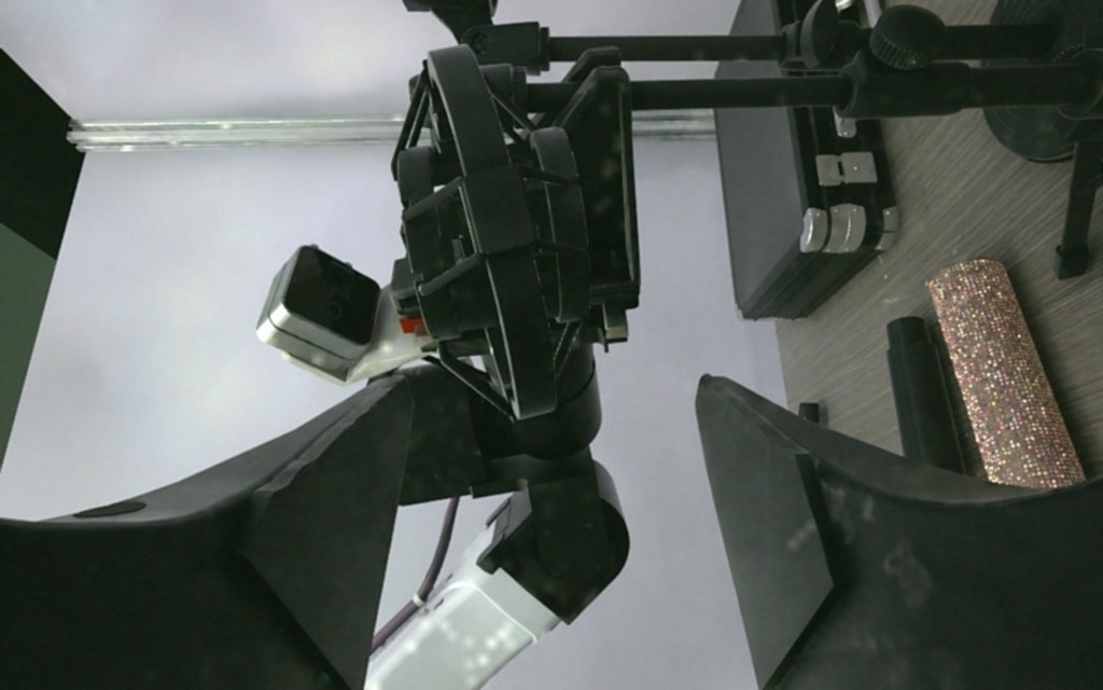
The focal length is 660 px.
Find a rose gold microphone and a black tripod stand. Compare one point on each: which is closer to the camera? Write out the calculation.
Rose gold microphone: pixel (986, 369), depth ≈ 34.4 cm
Black tripod stand: pixel (505, 279), depth ≈ 13.3 cm
Comparison: 13.3 < 34.4
Answer: black tripod stand
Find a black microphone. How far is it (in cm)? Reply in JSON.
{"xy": [929, 409], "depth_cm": 42.0}
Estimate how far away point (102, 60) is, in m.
0.830
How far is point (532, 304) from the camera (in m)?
0.135
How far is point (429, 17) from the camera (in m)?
0.782
